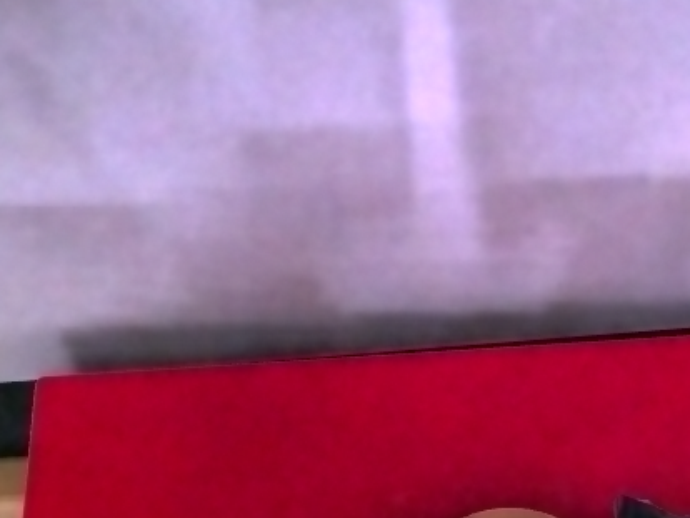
What distance separates point (x=315, y=25) from the camera in m? Tell me briefly.
Answer:
It's about 0.144m away.
What distance separates point (x=569, y=162) from the camera in m? Tell me briefly.
Answer:
It's about 0.162m away.
What distance separates point (x=492, y=199) from the camera in m? Tell me briefly.
Answer:
It's about 0.167m away.
What distance separates point (x=309, y=242) from the camera in m? Tell me briefly.
Answer:
It's about 0.172m away.
What distance separates point (x=24, y=164) from the camera in m? Tell me briefly.
Answer:
It's about 0.159m away.
